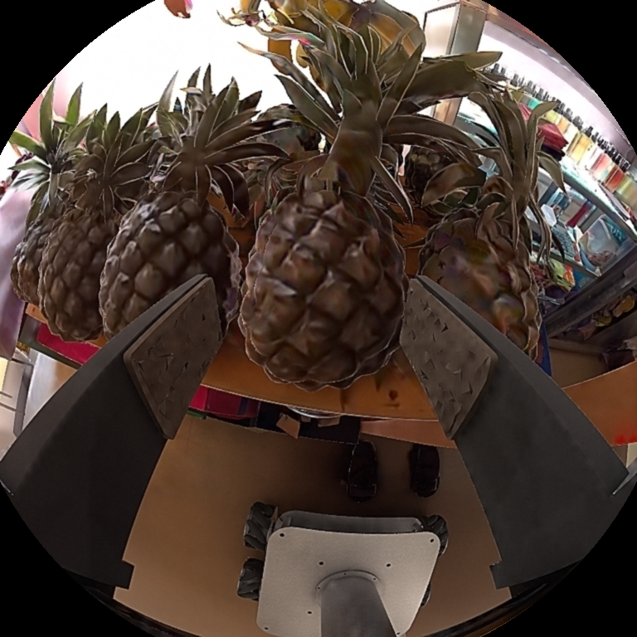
(1) Distance of the pineapple at (355, 277) from the lens? (Unit: cm) No need to be exact.
Solution: 10 cm
(2) Give the depth of the plastic container at (584, 245) relative to the camera. (Unit: cm) No need to be exact.
Solution: 51 cm
(3) What's the camera depth reading for the slipper at (363, 460)? (Unit: cm) No need to be exact.
Solution: 79 cm
(4) For the surface at (114, 333) and the surface at (473, 104), whose distance to the camera is larger?
Solution: the surface at (473, 104)
(5) Check: the surface at (216, 342) nearer than 6 cm to camera?
Solution: no
(6) Can you tell how far the surface at (458, 244) is from the camera? (Unit: cm) No need to be exact.
Solution: 12 cm
(7) I need the actual distance from the slipper at (363, 460) to the pineapple at (355, 277), not the on-screen one. (Unit: cm) No need to be exact.
Solution: 89 cm
